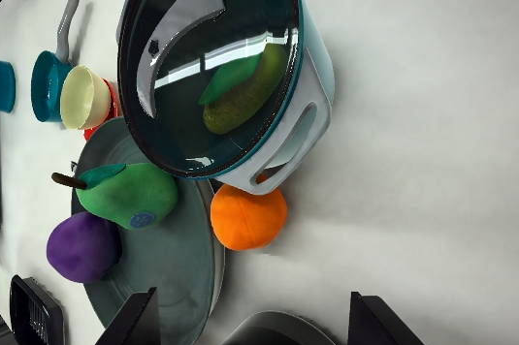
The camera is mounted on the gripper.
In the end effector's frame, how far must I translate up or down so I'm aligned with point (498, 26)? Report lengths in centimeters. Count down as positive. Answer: -10.7
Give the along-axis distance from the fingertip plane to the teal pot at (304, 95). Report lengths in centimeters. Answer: 2.3
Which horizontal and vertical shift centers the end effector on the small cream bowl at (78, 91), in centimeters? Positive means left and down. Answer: [+22.4, -12.0]
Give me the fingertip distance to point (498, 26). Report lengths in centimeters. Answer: 17.1
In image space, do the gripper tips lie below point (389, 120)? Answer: yes
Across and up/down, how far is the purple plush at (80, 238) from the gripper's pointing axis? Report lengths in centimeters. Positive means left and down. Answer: [+18.4, +5.7]
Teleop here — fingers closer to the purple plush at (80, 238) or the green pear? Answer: green pear
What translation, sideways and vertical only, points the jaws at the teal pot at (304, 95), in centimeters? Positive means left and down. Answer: [-1.9, -6.8]
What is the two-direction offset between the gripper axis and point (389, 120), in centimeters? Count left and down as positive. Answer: [-8.5, -6.4]
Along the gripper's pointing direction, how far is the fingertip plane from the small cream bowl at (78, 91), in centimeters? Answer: 25.7
